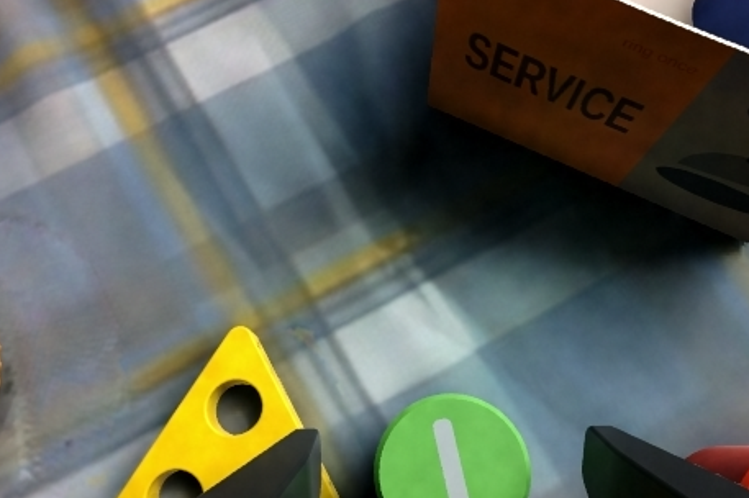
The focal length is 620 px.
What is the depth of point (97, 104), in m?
0.157
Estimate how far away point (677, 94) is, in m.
0.113
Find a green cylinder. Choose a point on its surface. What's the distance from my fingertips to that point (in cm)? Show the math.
Where the fingertips would meet: pixel (451, 455), depth ≈ 11.0 cm
Green cylinder: pixel (431, 490), depth ≈ 10.8 cm
Forward = object depth - fingertip depth = 10.8 - 11.0 = -0.2 cm
Right of the fingertips ≈ -0.4 cm
Down from the fingertips ≈ 0.6 cm
Total distance = sqrt(forward^2 + right^2 + down^2) = sqrt((-0.2)^2 + (-0.4)^2 + 0.6^2) = 0.7 cm
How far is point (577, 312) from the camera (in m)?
0.146
